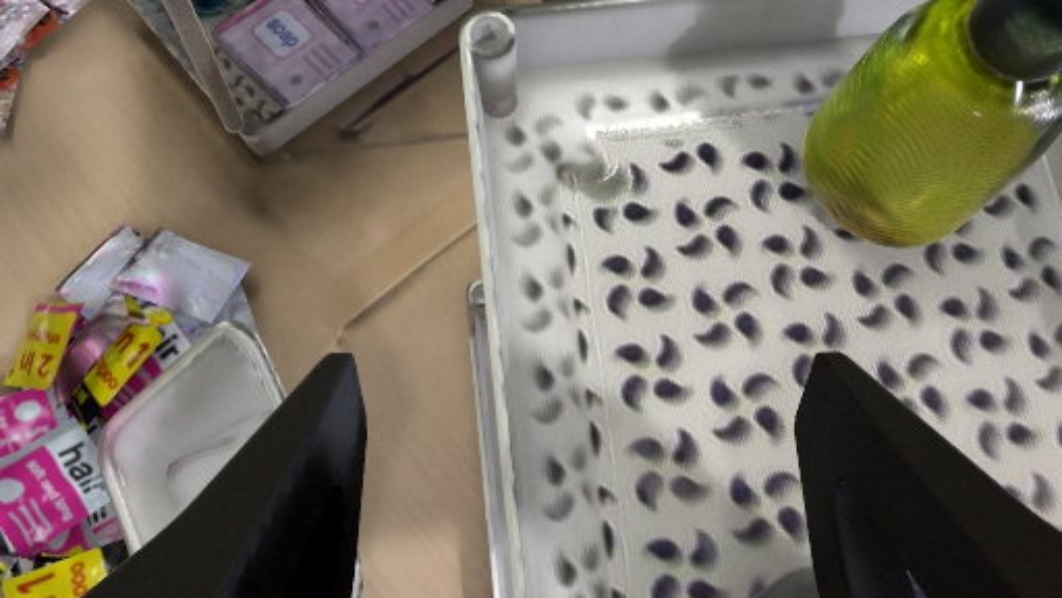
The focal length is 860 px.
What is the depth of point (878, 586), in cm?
9.2
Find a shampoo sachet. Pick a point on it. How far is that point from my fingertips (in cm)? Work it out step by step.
Where the fingertips would meet: at (582, 385), depth ≈ 10.5 cm
Shampoo sachet: at (196, 279), depth ≈ 45.5 cm
Forward = object depth - fingertip depth = 45.5 - 10.5 = 35.0 cm
Right of the fingertips ≈ -18.3 cm
Down from the fingertips ≈ -2.1 cm
Distance = sqrt(forward^2 + right^2 + down^2) = sqrt(35.0^2 + (-18.3)^2 + (-2.1)^2) = 39.6 cm
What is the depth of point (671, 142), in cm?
25.2
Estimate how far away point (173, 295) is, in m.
0.447
